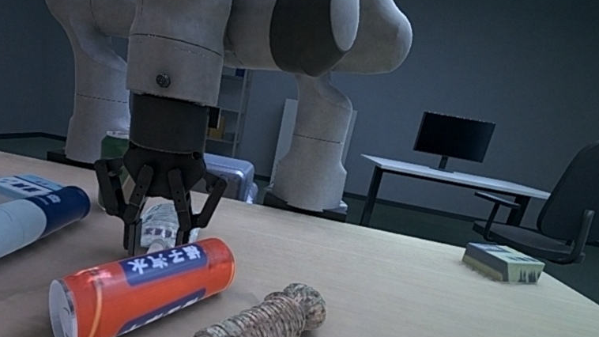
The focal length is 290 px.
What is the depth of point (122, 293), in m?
0.203
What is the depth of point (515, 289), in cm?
43.0
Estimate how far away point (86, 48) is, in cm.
60.7
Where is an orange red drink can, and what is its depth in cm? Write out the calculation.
Pixel: (122, 303)
Opposite edges: (130, 257), (152, 320)
Size in pixels = sqrt((152 - 130)^2 + (320 - 257)^2) = 67 px
Real size: about 5.0 cm
Distance from the camera = focal length * real size / size in pixels = 290 * 5.0 / 67 = 21.6 cm
